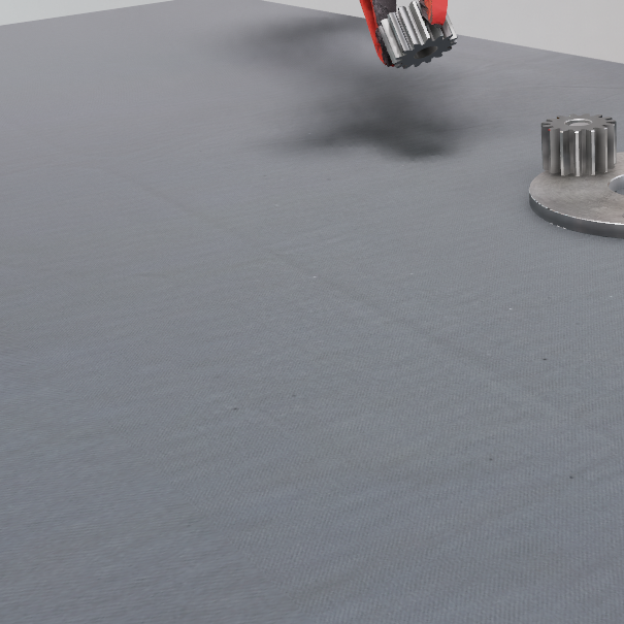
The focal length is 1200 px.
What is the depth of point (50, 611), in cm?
33.7
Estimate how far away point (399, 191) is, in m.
0.693
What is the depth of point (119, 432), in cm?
43.5
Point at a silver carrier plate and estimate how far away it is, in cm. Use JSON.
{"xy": [590, 211], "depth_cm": 61.2}
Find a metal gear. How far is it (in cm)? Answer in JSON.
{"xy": [408, 27], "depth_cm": 70.9}
